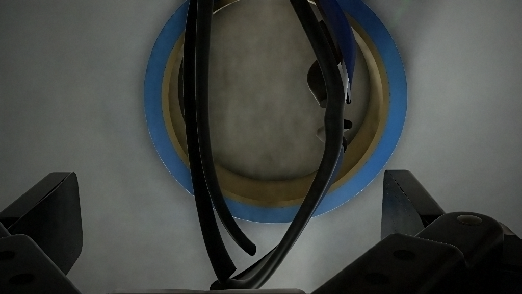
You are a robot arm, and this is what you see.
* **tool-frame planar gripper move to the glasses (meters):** 0.03 to the right, 0.03 up
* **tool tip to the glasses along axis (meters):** 0.02
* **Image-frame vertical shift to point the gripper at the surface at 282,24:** up
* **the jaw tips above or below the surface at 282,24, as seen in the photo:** below
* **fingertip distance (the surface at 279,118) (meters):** 0.09
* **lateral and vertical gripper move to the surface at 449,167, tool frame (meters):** 0.09 to the right, 0.02 down
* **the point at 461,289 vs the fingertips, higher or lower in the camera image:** lower
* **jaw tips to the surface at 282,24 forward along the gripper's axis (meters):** 0.09
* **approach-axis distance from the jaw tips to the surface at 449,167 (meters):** 0.09
